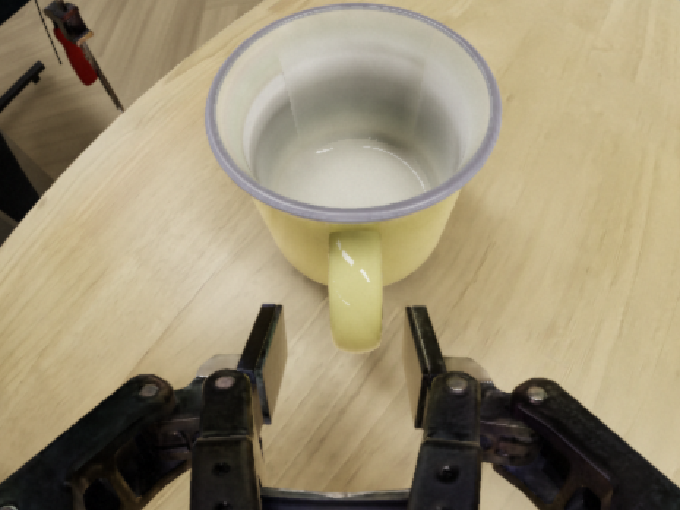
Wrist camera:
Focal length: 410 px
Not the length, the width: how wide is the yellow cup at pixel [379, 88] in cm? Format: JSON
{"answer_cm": 9.2}
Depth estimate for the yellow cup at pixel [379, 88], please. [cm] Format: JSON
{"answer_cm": 17.7}
